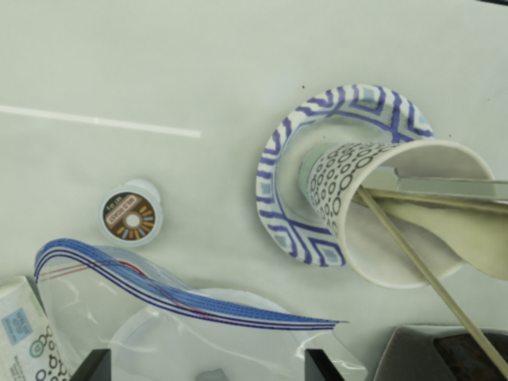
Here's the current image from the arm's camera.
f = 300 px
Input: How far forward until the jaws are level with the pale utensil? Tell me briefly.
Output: Roughly 0.020 m.
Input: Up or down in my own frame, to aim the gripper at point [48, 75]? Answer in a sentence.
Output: It's up in the gripper's frame.
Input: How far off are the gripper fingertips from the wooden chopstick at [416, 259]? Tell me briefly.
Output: Approximately 0.138 m.
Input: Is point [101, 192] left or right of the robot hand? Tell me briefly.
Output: Left, judging by the image.
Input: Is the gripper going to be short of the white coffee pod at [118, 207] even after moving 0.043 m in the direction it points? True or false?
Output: true
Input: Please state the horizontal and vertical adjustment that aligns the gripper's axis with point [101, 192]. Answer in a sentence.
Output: Shift 0.097 m to the left and 0.075 m up.
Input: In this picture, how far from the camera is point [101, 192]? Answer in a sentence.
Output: The depth is 0.270 m.
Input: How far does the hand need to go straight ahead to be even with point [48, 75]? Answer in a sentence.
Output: Point [48, 75] is 0.105 m ahead.
